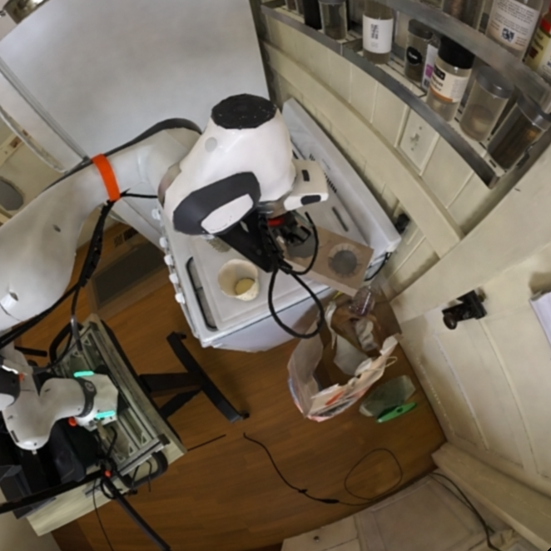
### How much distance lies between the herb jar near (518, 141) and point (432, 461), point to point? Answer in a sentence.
The vector from the herb jar near (518, 141) to point (432, 461) has a length of 1785mm.

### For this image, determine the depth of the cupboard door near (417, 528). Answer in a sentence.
The estimated depth of the cupboard door near (417, 528) from the camera is 805mm.

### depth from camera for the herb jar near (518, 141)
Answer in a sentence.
In camera coordinates, the herb jar near (518, 141) has a depth of 188mm.

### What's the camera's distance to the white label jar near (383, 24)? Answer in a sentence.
By my estimate, the white label jar near (383, 24) is 245mm from the camera.

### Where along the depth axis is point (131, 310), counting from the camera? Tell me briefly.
From the viewpoint of this photo, point (131, 310) is 1806mm away.

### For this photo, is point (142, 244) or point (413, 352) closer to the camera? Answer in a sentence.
Between point (142, 244) and point (413, 352), the one closer to the camera is point (413, 352).

